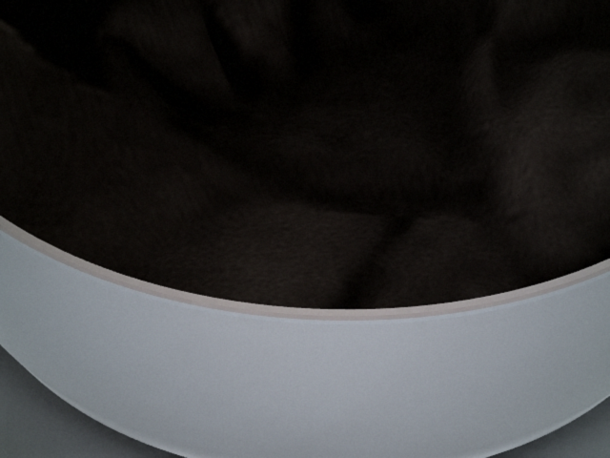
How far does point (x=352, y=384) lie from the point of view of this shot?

about 49.4 cm

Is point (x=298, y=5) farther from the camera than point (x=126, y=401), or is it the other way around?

point (x=298, y=5)

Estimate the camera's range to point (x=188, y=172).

about 59.7 cm

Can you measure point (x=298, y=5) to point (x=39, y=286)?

about 16.3 cm

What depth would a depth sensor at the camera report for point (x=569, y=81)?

about 59.8 cm

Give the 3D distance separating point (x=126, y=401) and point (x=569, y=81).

about 14.9 cm

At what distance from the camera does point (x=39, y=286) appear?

about 50.2 cm

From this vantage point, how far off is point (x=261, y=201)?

about 60.0 cm

